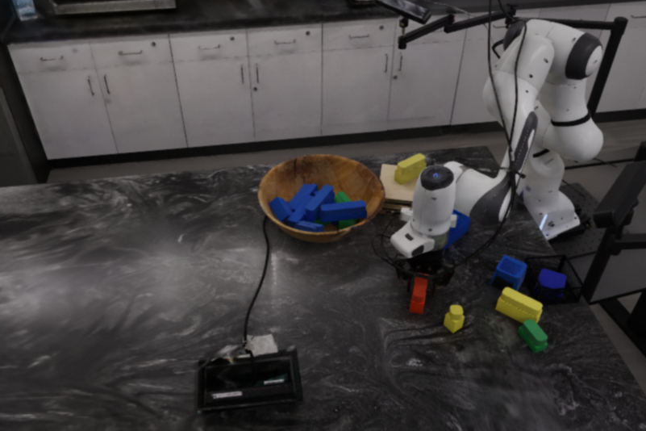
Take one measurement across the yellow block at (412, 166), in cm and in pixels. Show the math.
True span: about 9.9 cm
Opposite edges: (394, 176), (424, 161)
Apparent span = sqrt((424 - 394)^2 + (176 - 161)^2) = 34 px
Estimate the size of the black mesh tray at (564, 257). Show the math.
True span: about 12.5 cm
Opposite edges: (551, 255), (555, 303)
Apparent span = sqrt((555 - 551)^2 + (303 - 255)^2) = 48 px
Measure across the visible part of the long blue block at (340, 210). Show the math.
True span: about 12.7 cm
Opposite edges: (319, 213), (365, 208)
Apparent span = sqrt((365 - 319)^2 + (213 - 208)^2) = 46 px
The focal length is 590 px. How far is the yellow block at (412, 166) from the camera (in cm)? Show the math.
Distance = focal length * true span / apparent span = 590 * 9.9 / 34 = 171.8 cm
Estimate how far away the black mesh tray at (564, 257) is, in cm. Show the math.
Distance = focal length * true span / apparent span = 590 * 12.5 / 48 = 153.6 cm
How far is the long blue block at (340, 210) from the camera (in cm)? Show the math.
Distance = focal length * true span / apparent span = 590 * 12.7 / 46 = 162.9 cm
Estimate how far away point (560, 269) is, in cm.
151.8
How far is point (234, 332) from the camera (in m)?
1.391
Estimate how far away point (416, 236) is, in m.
1.300
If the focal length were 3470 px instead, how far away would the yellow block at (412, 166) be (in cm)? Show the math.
Distance = focal length * true span / apparent span = 3470 * 9.9 / 34 = 1010.4 cm
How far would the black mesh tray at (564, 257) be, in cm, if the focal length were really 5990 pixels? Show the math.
Distance = focal length * true span / apparent span = 5990 * 12.5 / 48 = 1559.9 cm
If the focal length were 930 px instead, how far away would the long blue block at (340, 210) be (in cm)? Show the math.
Distance = focal length * true span / apparent span = 930 * 12.7 / 46 = 256.8 cm
